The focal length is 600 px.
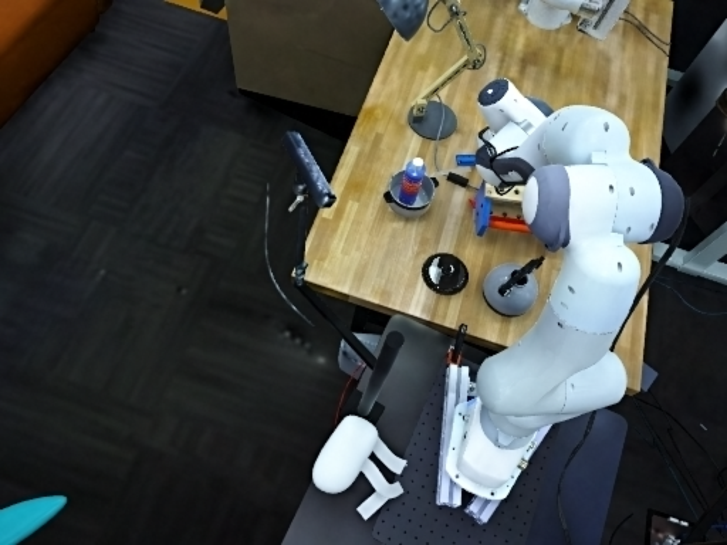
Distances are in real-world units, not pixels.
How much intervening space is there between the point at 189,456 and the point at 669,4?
232.6 cm

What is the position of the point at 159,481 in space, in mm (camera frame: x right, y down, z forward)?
(-669, 687, 1969)

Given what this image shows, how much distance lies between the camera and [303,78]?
2.43m

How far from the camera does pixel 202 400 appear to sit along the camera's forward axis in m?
2.10

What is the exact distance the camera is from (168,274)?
7.567 feet

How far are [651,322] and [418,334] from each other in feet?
4.62

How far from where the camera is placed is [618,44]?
2046mm

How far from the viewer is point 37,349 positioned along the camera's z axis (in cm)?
212.2

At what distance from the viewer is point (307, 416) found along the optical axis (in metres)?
2.12

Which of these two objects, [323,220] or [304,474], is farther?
[304,474]

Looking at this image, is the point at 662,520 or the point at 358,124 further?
the point at 662,520

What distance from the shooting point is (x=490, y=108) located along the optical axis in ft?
3.92

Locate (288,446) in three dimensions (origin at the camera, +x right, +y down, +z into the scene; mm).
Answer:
(-257, 599, 2064)

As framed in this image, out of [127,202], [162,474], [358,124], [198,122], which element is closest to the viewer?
[358,124]

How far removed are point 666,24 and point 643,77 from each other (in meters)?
0.30

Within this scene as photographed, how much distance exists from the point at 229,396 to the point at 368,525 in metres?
0.98

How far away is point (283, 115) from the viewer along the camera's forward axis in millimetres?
2721
